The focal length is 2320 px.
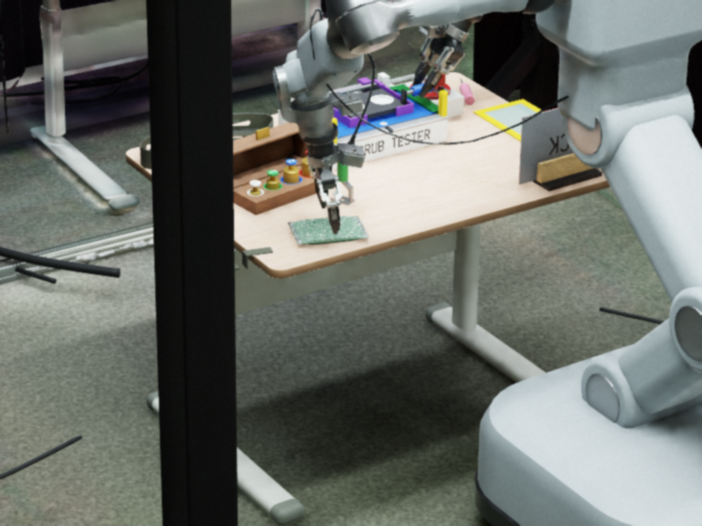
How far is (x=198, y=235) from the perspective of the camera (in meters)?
2.957

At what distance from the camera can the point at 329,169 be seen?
13.707 ft

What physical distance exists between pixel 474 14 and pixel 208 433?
1.081 meters

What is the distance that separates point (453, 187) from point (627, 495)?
2.393ft

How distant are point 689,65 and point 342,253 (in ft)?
5.652

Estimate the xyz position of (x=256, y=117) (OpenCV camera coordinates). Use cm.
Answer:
(-19.0, -29.2, 465.5)

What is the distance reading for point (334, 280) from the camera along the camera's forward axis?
4.840 metres

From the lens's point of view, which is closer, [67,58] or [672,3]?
[672,3]

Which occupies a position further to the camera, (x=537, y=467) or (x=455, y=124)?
(x=455, y=124)

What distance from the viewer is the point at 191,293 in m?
2.989

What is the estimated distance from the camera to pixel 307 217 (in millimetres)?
4327

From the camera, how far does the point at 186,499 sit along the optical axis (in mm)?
3136

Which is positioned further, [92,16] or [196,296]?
[92,16]

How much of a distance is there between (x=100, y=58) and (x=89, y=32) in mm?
78

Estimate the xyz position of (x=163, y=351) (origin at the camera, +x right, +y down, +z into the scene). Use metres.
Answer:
(-0.250, 0.117, 3.086)

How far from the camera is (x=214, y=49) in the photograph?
112.36 inches

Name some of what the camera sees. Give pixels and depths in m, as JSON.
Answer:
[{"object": "wooden holder", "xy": [551, 176], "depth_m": 4.461}]

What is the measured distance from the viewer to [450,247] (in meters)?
4.986
